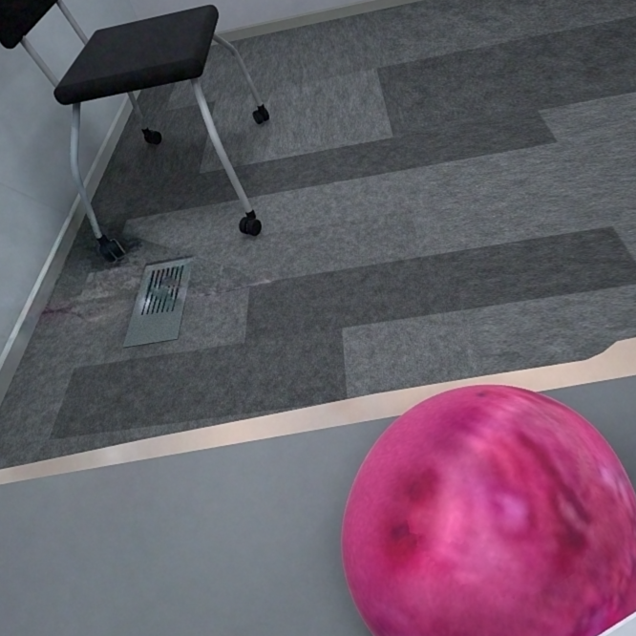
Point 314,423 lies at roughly 0.210 m from the camera.
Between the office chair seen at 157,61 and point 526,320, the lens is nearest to point 526,320.
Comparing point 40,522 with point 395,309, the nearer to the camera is point 40,522.
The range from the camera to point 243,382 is 1.216 m.
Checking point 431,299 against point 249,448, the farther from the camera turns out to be point 431,299.
